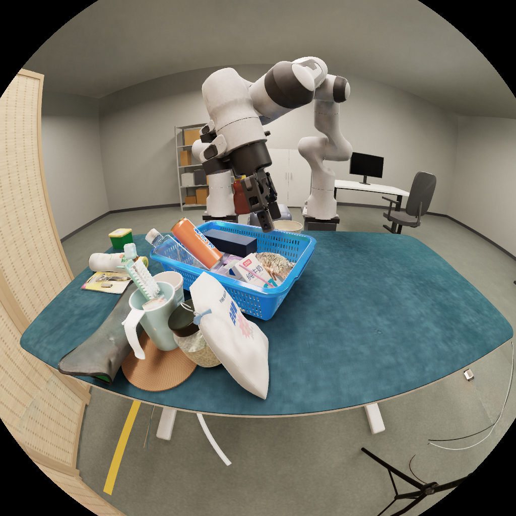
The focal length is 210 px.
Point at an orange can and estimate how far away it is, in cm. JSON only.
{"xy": [183, 226], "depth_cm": 48.7}
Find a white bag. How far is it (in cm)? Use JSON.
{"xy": [210, 307], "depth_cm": 23.5}
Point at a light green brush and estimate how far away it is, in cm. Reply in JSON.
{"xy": [135, 270], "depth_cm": 28.1}
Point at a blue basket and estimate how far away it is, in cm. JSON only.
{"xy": [307, 249], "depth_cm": 45.2}
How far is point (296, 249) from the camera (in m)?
0.537
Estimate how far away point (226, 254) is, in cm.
58.1
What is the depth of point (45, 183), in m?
0.613
